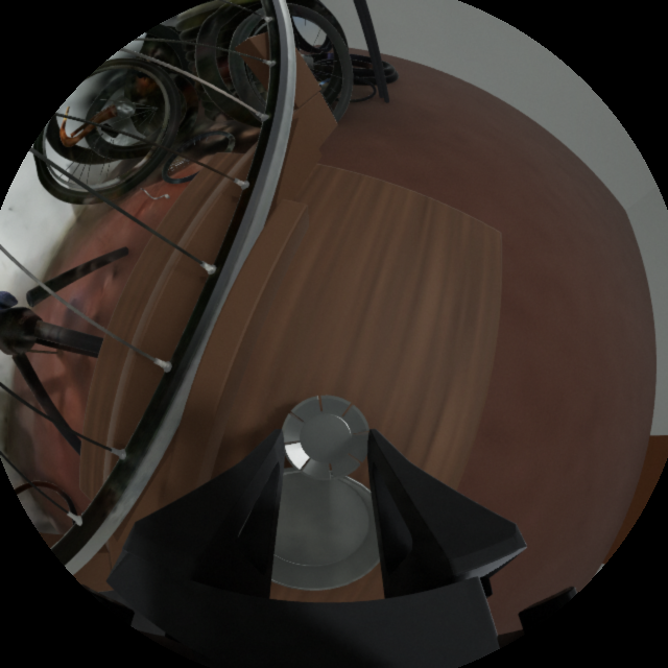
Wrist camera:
Prompt: Estimate how far the point at 392,506 lies from the black bicycle wheel @ 173,123 in the physical scene.
A) 124.7 cm B) 65.7 cm C) 236.8 cm D) 34.6 cm
Response: A)

Prompt: What's the depth to the black bicycle wheel @ 173,123?
A) 110.6 cm B) 57.8 cm
Response: B)

Prompt: How far is the black bike repair stand @ 94,343 from me, looking through this camera?
A) 14.8 cm B) 29.7 cm
Response: B)

Prompt: Depth estimate for the round light grey disc @ 333,432, please.
A) 16.3 cm B) 10.7 cm
Response: B)

Prompt: Quick one: depth of the point at 384,474?
A) 10.9 cm B) 16.8 cm C) 7.2 cm
Response: C)

Prompt: Need to know if the point at 327,421 is further from the camera than the point at 260,88.
A) No B) Yes
Response: A)

Prompt: Along the camera's viewing axis, how much farther is the point at 397,75 than the point at 392,506?
A) 77.5 cm B) 162.7 cm
Response: A)

Prompt: Compute the depth of the point at 268,482 in camera coordinates.
A) 8.4 cm B) 13.9 cm
Response: A)

